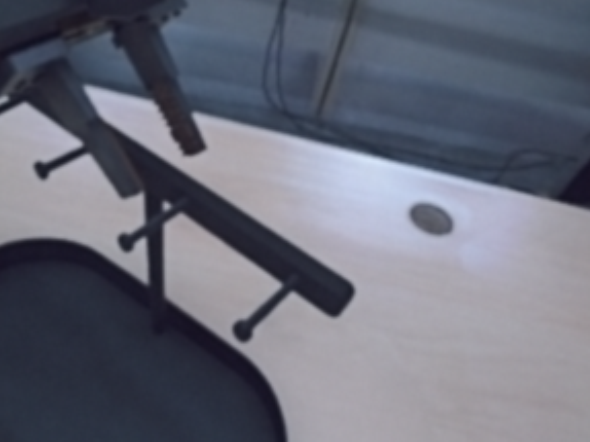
From the lens, the spot at x=21, y=210 is about 41.5 centimeters away.
The spot at x=235, y=116 sits deeper in the scene than the spot at x=531, y=204, by 103.5 centimeters.
The spot at x=19, y=323 lies at roughly 34.0 centimeters from the camera.
